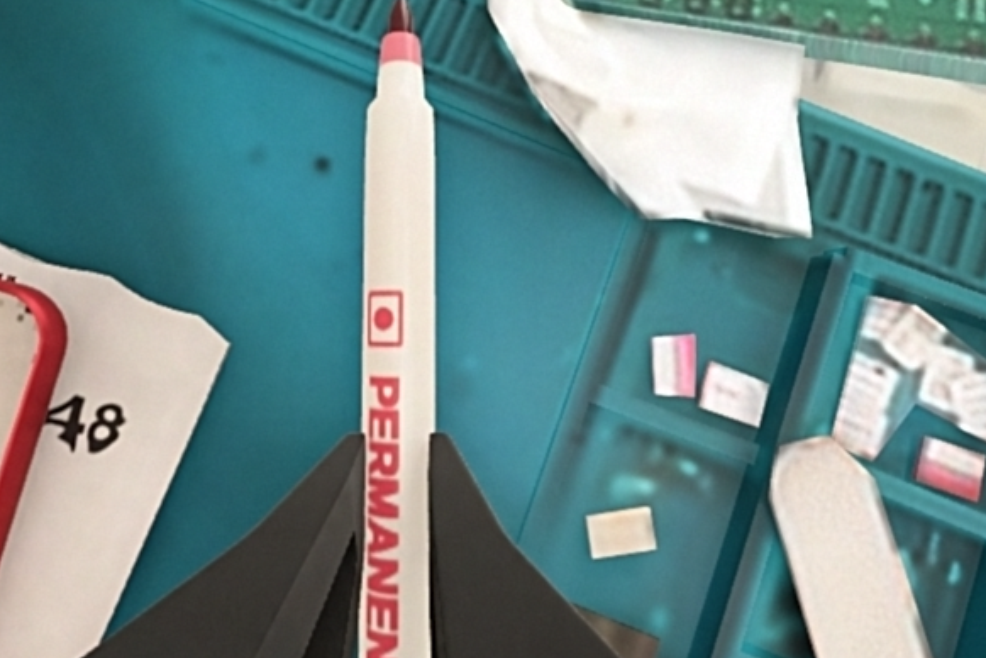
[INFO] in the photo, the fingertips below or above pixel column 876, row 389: Below
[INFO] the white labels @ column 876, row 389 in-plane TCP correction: Right: 93 mm, up: 1 mm
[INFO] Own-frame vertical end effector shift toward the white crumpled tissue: Up
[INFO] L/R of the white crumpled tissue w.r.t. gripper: Right
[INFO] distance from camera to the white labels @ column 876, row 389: 113 mm
